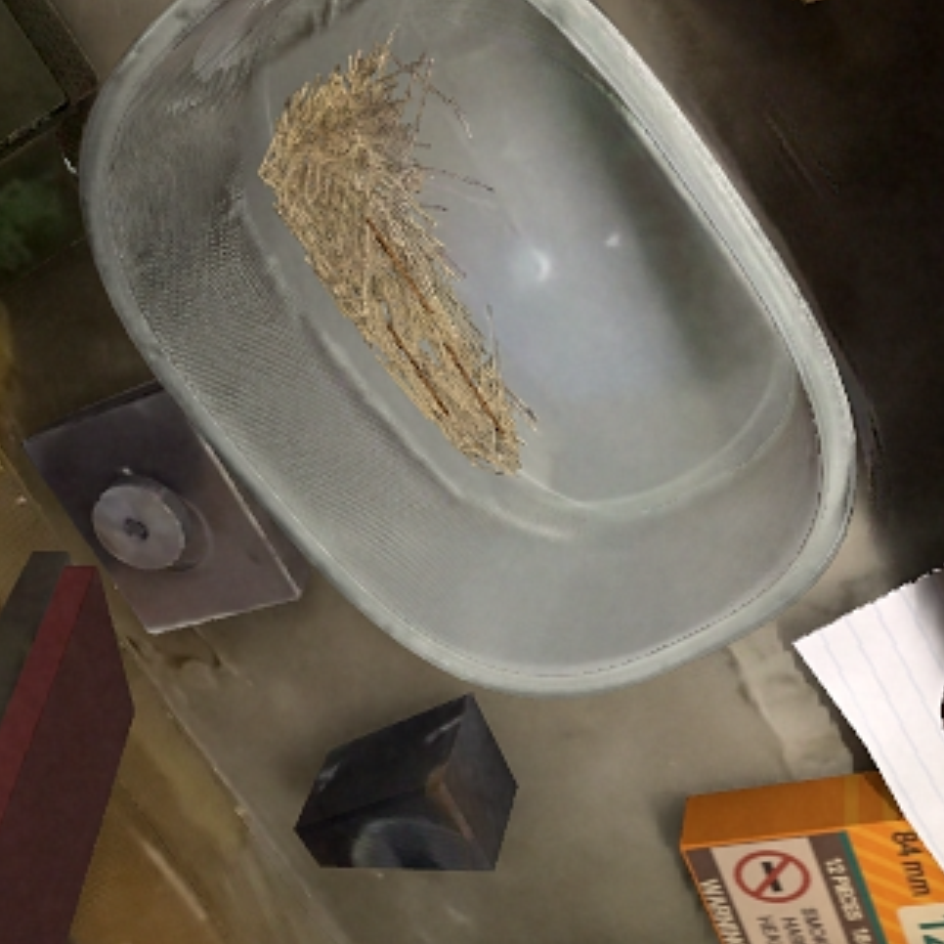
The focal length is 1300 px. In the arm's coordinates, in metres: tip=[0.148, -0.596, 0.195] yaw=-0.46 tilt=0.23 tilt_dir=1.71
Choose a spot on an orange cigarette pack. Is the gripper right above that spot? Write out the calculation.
Orange cigarette pack: pixel (813, 866)
Spot straight below the gripper: (620, 204)
Gap right in the image ≈ 0.056 m
Gap up in the image ≈ -0.164 m
Image right, in the arm's axes = (cos(yaw), sin(yaw)) = (cos(-0.46), sin(-0.46)) = (0.896, -0.444)
Image up, in the arm's axes = (-sin(yaw), cos(yaw)) = (0.444, 0.896)
Move = gap right × image right + gap up × image up = 0.056 × (0.896, -0.444) + (-0.164) × (0.444, 0.896) = (-0.023, -0.172) m
New position = tip + move = (0.148, -0.596) + (-0.023, -0.172) = (0.125, -0.768) m
Length of the move = √((-0.023)² + (-0.172)²) = 0.174 m
Lined up (within 0.02 m)? 0.174 ≥ 0.02, so no
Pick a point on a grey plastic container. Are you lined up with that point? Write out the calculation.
Grey plastic container: pixel (699, 332)
Spot straight below the gripper: (620, 204)
Gap right in the image ≈ 0.018 m
Gap up in the image ≈ -0.028 m
Image right, in the arm's axes = (cos(yaw), sin(yaw)) = (cos(-0.46), sin(-0.46)) = (0.896, -0.444)
Image up, in the arm's axes = (-sin(yaw), cos(yaw)) = (0.444, 0.896)
Move = gap right × image right + gap up × image up = 0.018 × (0.896, -0.444) + (-0.028) × (0.444, 0.896) = (0.004, -0.033) m
New position = tip + move = (0.148, -0.596) + (0.004, -0.033) = (0.152, -0.629) m
Length of the move = √(0.004² + (-0.033)²) = 0.033 m
Lined up (within 0.02 m)? 0.033 ≥ 0.02, so no
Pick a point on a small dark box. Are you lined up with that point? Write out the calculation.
Small dark box: pixel (382, 801)
Spot straight below the gripper: (620, 204)
Gap right in the image ≈ -0.054 m
Gap up in the image ≈ -0.154 m
Image right, in the arm's axes = (cos(yaw), sin(yaw)) = (cos(-0.46), sin(-0.46)) = (0.896, -0.444)
Image up, in the arm's axes = (-sin(yaw), cos(yaw)) = (0.444, 0.896)
Move = gap right × image right + gap up × image up = -0.054 × (0.896, -0.444) + (-0.154) × (0.444, 0.896) = (-0.117, -0.114) m
New position = tip + move = (0.148, -0.596) + (-0.117, -0.114) = (0.031, -0.710) m
Length of the move = √((-0.117)² + (-0.114)²) = 0.163 m
Lined up (within 0.02 m)? 0.163 ≥ 0.02, so no
